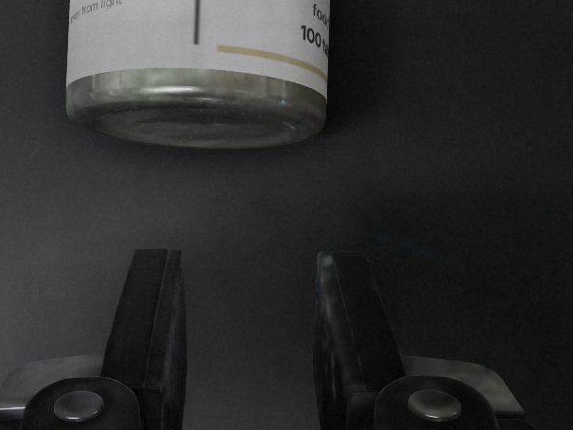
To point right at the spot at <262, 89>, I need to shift 0.2 centimeters right and 2.5 centimeters up.
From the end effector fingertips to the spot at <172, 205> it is 6.9 centimeters.
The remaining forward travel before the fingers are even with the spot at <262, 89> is 3.1 centimeters.
